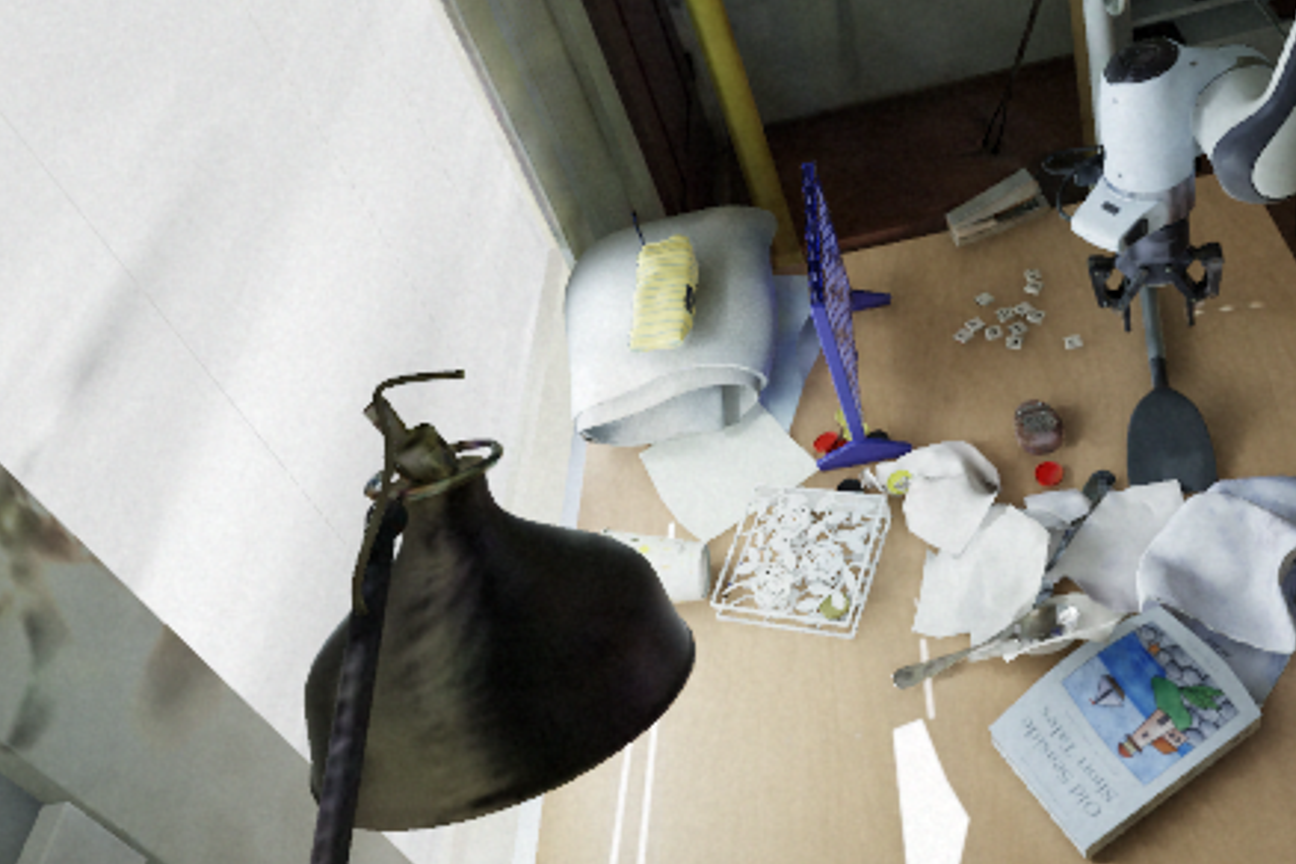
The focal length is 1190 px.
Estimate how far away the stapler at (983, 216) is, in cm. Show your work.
Actual span: about 13.0 cm
Endpoints: (950, 233), (1038, 189)
Apparent span = sqrt((1038 - 950)^2 + (233 - 189)^2) = 98 px
Distance from the camera = focal length * actual span / apparent span = 1190 * 13.0 / 98 = 157.9 cm
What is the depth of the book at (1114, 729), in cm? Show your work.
Actual span: about 20.4 cm
Endpoints: (1032, 792), (1215, 652)
Apparent span = sqrt((1215 - 1032)^2 + (792 - 652)^2) = 230 px
Distance from the camera = focal length * actual span / apparent span = 1190 * 20.4 / 230 = 105.5 cm
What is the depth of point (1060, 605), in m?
1.15
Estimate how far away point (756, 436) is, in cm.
142.0
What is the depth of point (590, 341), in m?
1.50
